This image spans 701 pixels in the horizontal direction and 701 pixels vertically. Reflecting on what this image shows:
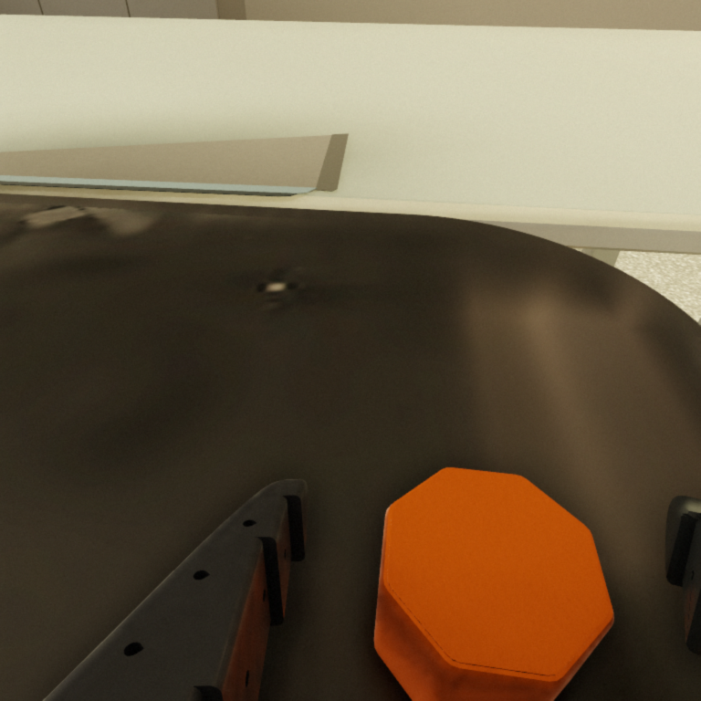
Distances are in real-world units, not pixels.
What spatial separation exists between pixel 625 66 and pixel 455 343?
1.791ft

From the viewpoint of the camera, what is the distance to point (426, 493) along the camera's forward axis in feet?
0.243

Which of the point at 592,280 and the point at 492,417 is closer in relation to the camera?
the point at 492,417

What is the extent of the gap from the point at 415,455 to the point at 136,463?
5.9cm

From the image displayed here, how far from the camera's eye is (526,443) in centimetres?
11.0

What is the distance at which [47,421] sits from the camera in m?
0.113

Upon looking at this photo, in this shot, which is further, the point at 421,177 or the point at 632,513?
the point at 421,177

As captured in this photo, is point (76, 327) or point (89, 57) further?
point (89, 57)

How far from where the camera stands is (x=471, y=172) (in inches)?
9.87

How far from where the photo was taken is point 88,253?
0.177 metres

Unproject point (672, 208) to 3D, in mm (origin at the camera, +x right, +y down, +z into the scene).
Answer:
(140, -62, 216)

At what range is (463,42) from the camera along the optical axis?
25.76 inches

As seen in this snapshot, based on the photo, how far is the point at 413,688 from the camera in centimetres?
6.8

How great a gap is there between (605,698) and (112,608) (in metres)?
0.077

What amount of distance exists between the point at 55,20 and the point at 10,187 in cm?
81.5

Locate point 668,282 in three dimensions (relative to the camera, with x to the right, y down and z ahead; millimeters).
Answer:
(1038, -222, 1616)

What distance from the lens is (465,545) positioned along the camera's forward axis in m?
0.068
